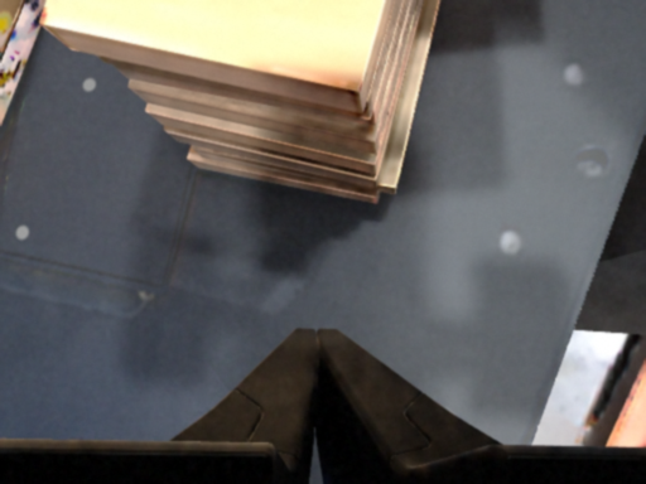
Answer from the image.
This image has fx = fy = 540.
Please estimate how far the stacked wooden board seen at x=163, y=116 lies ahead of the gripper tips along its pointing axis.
4.5 inches
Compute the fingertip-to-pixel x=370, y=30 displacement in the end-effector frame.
right 0.6 inches, up 2.5 inches and forward 1.6 inches
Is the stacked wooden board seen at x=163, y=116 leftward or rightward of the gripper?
left
